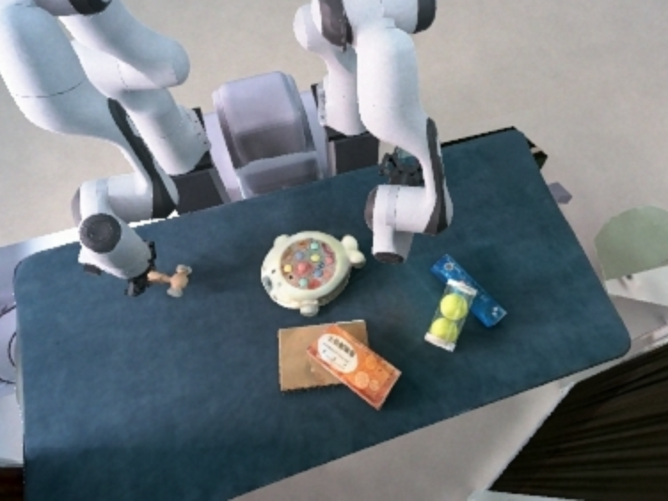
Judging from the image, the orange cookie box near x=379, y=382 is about 7.8 inches long.
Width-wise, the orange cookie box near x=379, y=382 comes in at 3.8 inches.
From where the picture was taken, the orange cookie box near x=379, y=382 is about 43.9 inches away.
